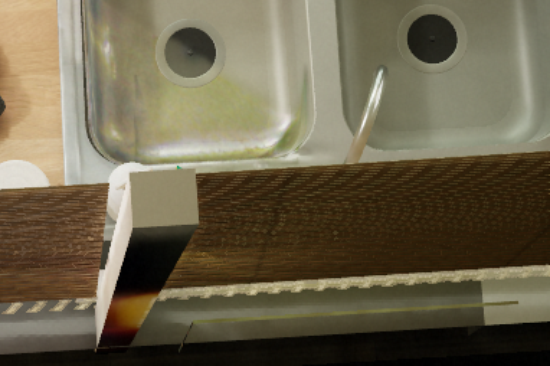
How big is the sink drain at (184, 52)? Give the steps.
True size ≈ 8.4 cm
Opposite edges: (164, 52), (215, 52)
Size in the image = 215 − 164 = 51 px
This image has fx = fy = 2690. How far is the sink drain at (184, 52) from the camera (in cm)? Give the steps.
Distance = focal length × true size / size in the image = 2690 × 8.4 / 51 = 443.1 cm
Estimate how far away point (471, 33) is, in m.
4.387
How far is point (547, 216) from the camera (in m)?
3.428
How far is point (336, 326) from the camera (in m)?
4.270
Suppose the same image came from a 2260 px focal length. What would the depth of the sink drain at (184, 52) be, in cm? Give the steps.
Distance = focal length × true size / size in the image = 2260 × 8.4 / 51 = 372.2 cm
